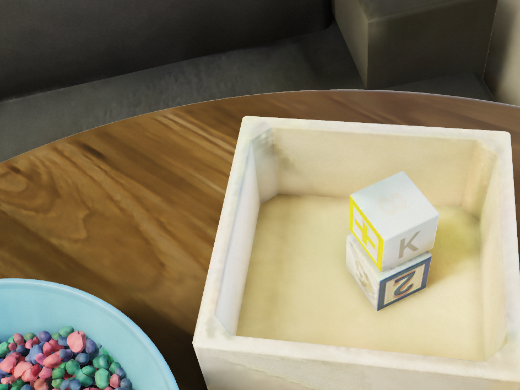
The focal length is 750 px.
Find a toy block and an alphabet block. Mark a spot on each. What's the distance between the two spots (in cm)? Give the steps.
Toy block: pixel (374, 221), depth ≈ 33.2 cm
Alphabet block: pixel (401, 279), depth ≈ 35.7 cm
Difference in the image plane ≈ 3.3 cm
Depth difference = 35.7 - 33.2 = 2.5 cm
Distance = sqrt(difference in the image plane^2 + depth difference^2) = sqrt(3.3^2 + 2.5^2) = 4.1 cm
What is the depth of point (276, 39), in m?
1.465
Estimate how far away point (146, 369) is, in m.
0.308
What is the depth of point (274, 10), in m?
1.422
